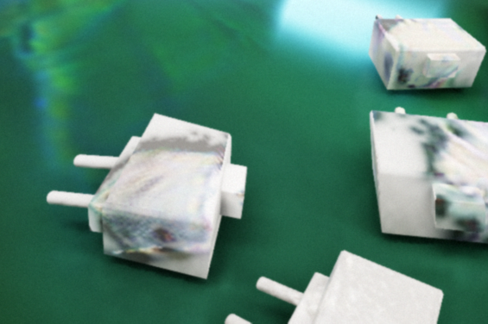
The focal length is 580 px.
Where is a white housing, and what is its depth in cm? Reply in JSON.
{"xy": [163, 193], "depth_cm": 17.2}
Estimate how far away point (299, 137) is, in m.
0.248
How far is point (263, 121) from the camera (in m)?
0.254
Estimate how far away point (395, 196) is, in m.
0.197
